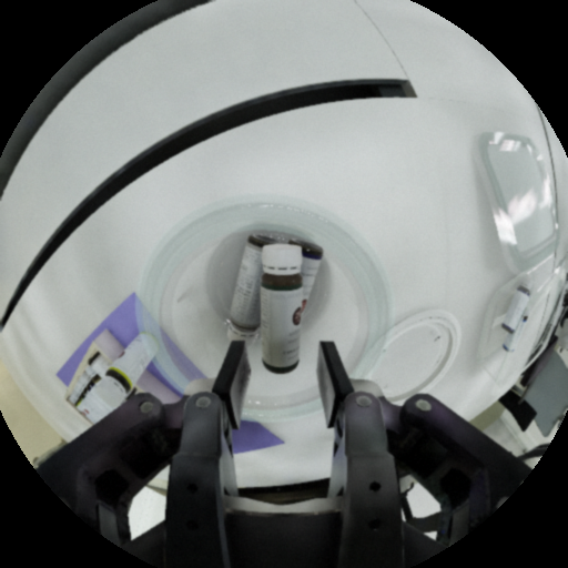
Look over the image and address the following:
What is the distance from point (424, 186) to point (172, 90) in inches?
8.42

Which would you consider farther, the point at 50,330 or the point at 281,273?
the point at 50,330

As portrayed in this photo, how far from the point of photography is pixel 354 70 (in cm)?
9.9

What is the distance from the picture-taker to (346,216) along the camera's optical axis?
143mm

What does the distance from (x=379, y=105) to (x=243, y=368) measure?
7.68 inches

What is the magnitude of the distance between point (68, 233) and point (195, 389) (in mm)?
401

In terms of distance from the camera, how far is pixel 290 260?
0.352ft

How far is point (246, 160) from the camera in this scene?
0.417 feet

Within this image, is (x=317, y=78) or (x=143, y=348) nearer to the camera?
(x=317, y=78)

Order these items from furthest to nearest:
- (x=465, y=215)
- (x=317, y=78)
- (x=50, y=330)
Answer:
(x=50, y=330) → (x=465, y=215) → (x=317, y=78)

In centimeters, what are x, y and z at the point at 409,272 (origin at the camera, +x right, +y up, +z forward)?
(10.6, 1.0, 15.9)

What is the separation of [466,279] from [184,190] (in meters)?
0.27

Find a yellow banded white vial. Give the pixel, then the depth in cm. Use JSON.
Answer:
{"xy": [124, 367], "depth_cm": 12.1}

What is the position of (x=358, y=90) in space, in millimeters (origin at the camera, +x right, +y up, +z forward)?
(97, 251, 185)

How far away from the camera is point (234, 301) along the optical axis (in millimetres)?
140

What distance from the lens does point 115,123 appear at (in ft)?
0.34

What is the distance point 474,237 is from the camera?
0.15 m

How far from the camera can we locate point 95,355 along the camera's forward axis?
0.16m
